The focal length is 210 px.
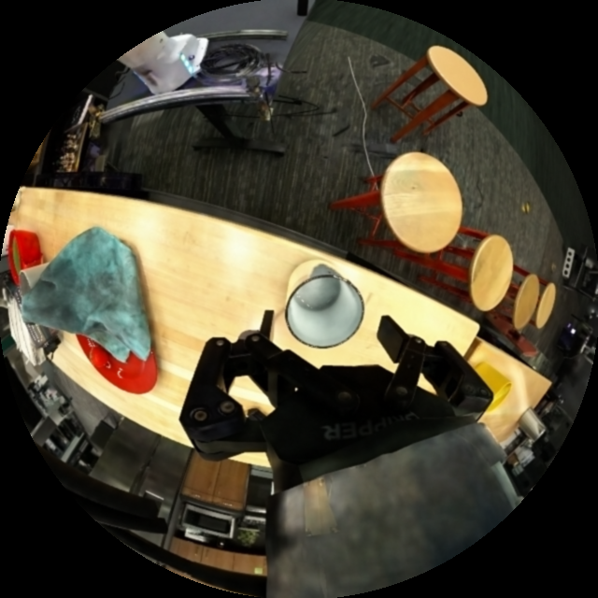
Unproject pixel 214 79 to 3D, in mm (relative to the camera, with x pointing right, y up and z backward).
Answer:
(-212, 550, -277)

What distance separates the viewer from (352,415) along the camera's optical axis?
2.55 inches

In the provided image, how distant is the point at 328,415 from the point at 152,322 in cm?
33.7

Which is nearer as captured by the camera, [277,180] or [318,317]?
[318,317]

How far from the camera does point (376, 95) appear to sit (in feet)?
2.708

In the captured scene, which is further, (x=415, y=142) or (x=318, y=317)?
(x=415, y=142)

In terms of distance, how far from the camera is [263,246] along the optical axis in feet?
0.831

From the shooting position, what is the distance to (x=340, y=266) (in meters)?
0.266

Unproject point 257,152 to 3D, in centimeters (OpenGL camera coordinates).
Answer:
(-24.4, 85.8, -99.2)

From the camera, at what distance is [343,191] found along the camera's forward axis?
1.085 m

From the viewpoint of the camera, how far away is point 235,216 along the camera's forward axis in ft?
3.697

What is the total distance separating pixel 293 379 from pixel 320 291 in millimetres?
196

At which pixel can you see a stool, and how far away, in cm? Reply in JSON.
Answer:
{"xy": [409, 186], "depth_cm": 49.6}

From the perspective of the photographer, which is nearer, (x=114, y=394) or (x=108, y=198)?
(x=108, y=198)

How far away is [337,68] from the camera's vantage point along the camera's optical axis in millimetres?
745

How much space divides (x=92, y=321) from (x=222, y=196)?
3.503 feet

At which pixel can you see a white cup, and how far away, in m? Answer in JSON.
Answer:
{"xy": [325, 303], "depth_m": 0.272}

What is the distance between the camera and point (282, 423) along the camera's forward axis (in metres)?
0.063

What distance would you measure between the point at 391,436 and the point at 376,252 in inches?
51.57

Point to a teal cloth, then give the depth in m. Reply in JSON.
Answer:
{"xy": [100, 287], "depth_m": 0.229}
